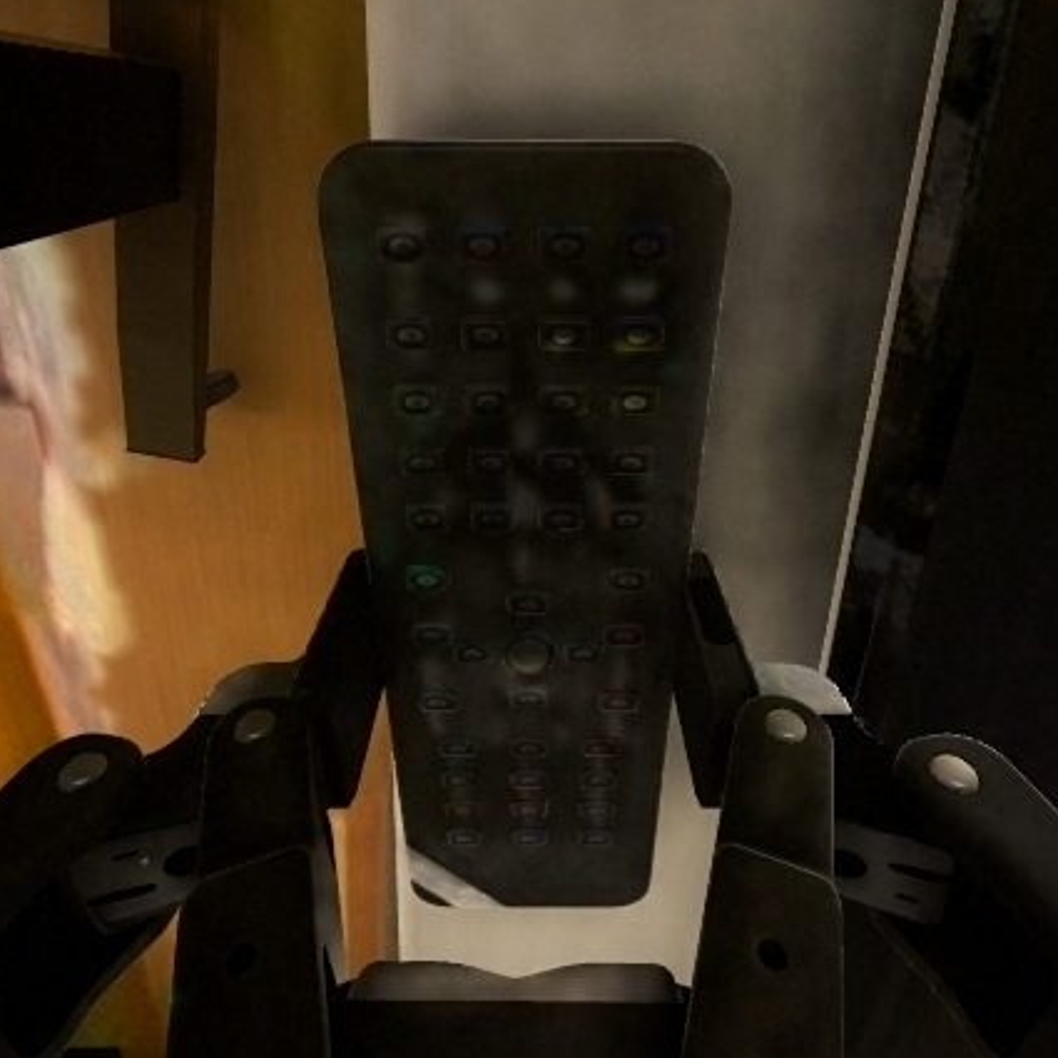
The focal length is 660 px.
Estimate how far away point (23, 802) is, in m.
0.07
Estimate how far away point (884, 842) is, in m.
0.08
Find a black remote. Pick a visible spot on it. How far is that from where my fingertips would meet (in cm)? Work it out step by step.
Where the fingertips would meet: pixel (530, 578), depth ≈ 13.3 cm
Black remote: pixel (566, 337), depth ≈ 9.2 cm
Ahead = object depth − fingertip depth = 9.2 − 13.3 = -4.1 cm
Right of the fingertips ≈ 0.6 cm
Down from the fingertips ≈ -4.1 cm
Total distance = √(ahead² + right² + down²) = √((-4.1)² + 0.6² + (-4.1)²) = 5.8 cm
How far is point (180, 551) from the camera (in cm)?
86.2
